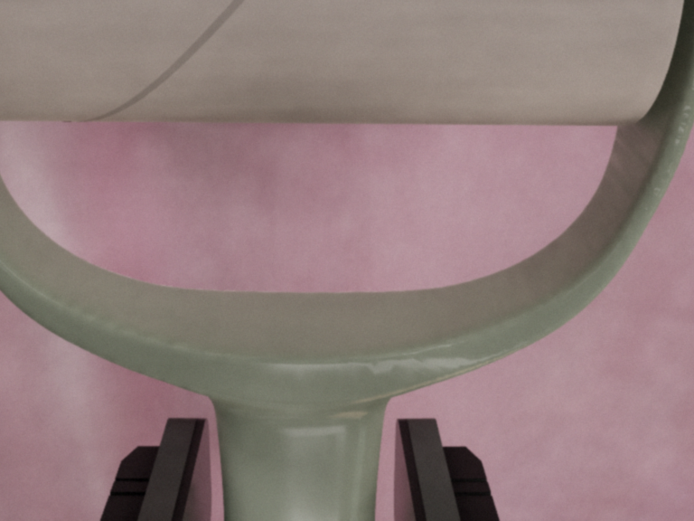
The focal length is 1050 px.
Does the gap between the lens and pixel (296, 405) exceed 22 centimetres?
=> no
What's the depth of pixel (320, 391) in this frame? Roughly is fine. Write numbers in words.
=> sixteen centimetres
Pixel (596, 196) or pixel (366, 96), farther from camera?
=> pixel (596, 196)
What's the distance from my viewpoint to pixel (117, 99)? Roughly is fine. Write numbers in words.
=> fourteen centimetres
